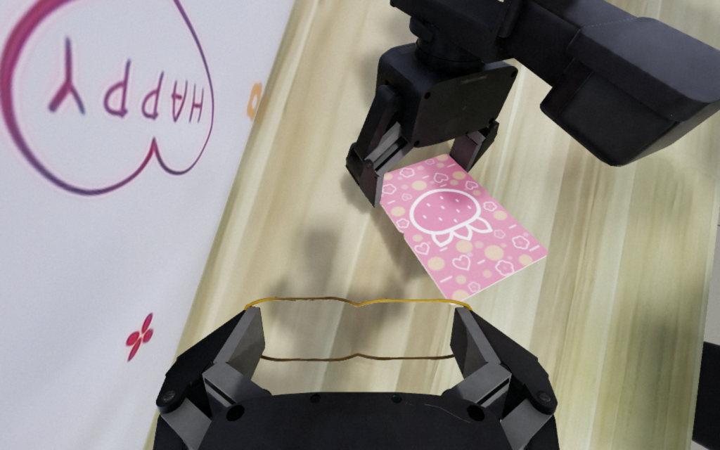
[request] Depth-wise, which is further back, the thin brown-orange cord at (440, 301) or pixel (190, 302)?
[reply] Pixel (190, 302)
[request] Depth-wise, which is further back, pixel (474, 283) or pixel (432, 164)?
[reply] Pixel (432, 164)
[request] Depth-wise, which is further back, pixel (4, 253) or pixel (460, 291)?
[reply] Pixel (460, 291)
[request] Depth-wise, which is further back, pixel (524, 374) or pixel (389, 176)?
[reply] Pixel (389, 176)
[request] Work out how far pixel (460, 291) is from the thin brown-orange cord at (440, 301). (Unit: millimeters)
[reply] 63 mm
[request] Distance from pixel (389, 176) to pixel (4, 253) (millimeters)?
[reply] 236 mm
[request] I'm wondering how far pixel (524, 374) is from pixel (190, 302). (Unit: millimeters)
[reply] 321 mm
